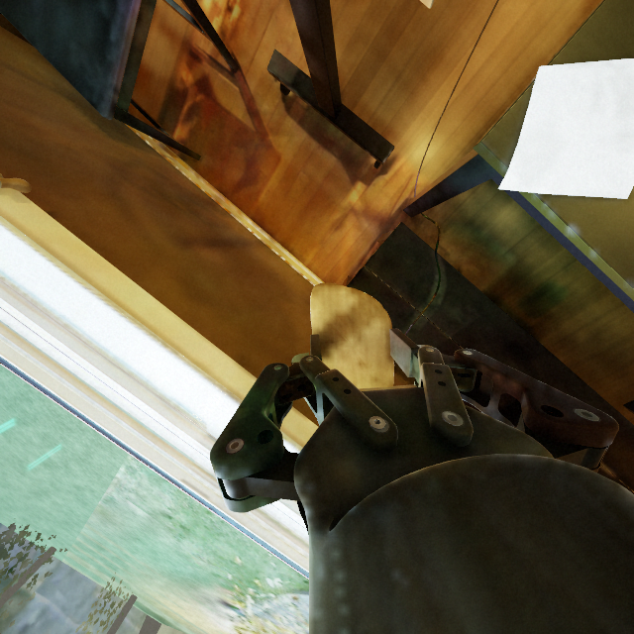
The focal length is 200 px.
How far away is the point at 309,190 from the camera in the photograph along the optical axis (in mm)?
1060

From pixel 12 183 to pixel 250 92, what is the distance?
1.114 m

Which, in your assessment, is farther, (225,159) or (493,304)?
(225,159)

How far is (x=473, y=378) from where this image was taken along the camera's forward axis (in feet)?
0.368

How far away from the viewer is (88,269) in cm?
31.2

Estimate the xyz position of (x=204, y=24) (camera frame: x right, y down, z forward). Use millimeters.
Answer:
(-415, -1081, 744)

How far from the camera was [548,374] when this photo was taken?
716mm

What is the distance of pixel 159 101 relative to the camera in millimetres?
1047

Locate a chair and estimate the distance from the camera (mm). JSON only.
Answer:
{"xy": [85, 33], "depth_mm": 620}

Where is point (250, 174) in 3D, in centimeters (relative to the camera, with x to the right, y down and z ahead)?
(-36.0, -76.6, 108.6)

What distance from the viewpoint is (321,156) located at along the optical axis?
3.280ft

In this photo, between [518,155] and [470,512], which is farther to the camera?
[518,155]

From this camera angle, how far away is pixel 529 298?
1043 mm

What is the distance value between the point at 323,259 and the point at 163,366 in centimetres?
99.5

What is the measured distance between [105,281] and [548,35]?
5.279ft

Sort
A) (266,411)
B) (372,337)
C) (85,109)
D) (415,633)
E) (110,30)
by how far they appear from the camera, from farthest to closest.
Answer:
(85,109)
(110,30)
(372,337)
(266,411)
(415,633)

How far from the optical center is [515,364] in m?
0.724

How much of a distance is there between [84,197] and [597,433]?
788 millimetres
